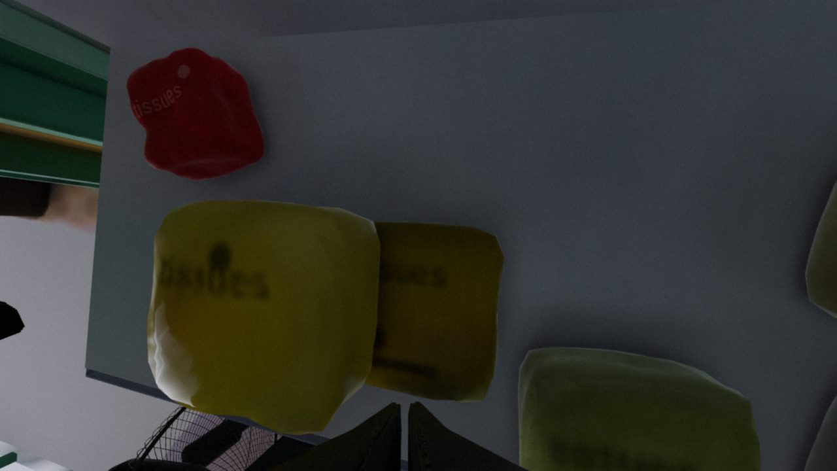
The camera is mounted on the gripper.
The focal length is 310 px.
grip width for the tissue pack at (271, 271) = 10.8 cm
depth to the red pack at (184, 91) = 22.6 cm
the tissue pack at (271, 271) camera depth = 13.1 cm
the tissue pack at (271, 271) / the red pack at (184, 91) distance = 18.7 cm
